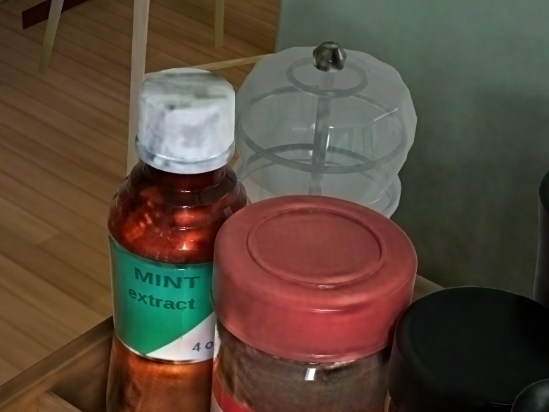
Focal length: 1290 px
Depth to the surface at column 313, row 355, please. -> 33.1 cm.
How far does the camera sit from the surface at column 441, row 342? -> 32.7 cm.
Estimate the camera's range to the surface at column 485, row 288. -> 34.8 cm.
In this image, which is closer: the surface at column 84, row 378 or the surface at column 274, row 220? -> The surface at column 274, row 220.
